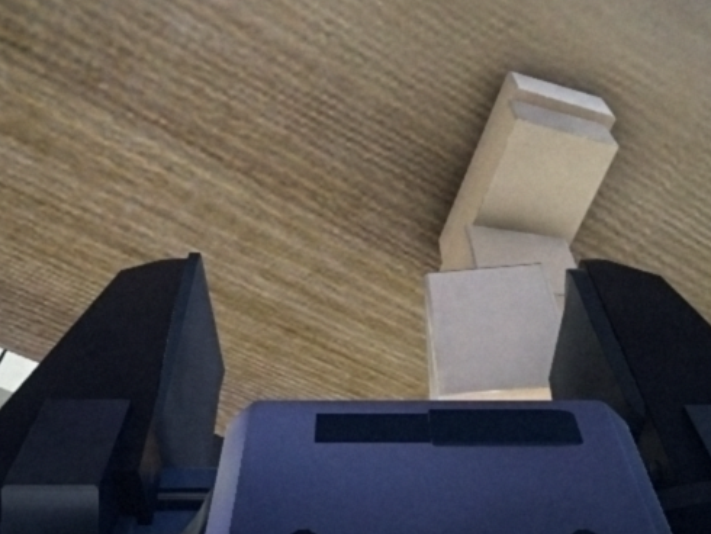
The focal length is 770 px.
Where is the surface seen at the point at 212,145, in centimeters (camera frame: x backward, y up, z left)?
(-23.7, 3.7, 4.4)

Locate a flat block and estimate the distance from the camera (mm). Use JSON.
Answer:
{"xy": [541, 161], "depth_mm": 206}

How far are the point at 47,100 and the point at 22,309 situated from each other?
0.266 ft

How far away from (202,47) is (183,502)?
16.2 cm

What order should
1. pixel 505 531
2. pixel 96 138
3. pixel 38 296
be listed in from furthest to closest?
pixel 38 296 → pixel 96 138 → pixel 505 531

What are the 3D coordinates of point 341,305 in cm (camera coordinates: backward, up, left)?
(-27.0, -1.3, 0.5)

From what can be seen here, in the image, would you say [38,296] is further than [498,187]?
Yes

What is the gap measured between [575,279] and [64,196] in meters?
0.18

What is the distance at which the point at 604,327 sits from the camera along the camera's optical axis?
103mm

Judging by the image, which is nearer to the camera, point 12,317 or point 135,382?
point 135,382

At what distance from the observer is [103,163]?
24.1 cm

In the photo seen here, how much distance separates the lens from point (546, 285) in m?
0.18

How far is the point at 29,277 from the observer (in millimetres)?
265

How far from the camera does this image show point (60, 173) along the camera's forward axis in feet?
0.80

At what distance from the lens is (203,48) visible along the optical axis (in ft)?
0.72

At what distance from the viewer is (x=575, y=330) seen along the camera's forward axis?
0.367 ft

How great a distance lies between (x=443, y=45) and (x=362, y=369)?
0.12 meters

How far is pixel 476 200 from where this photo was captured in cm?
21.9
